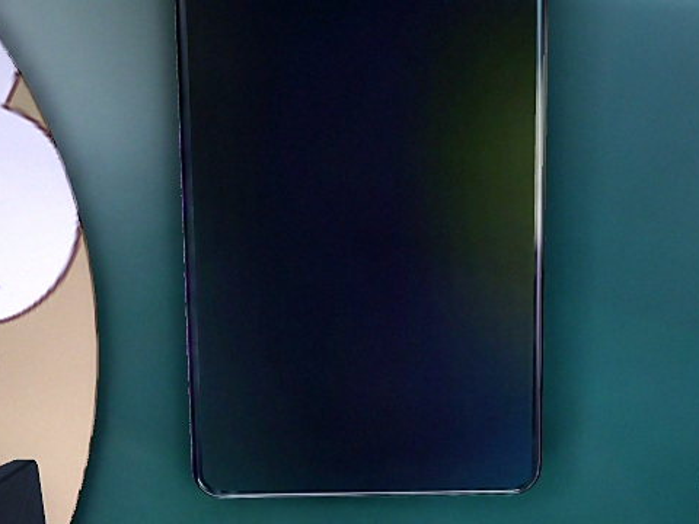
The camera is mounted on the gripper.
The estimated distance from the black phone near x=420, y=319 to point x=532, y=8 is 2.5 in.
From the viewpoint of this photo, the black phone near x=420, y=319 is 7.4 in away.
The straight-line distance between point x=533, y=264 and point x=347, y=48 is 2.2 in.
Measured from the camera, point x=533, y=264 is 7.4 in away.
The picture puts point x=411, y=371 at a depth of 7.5 in.
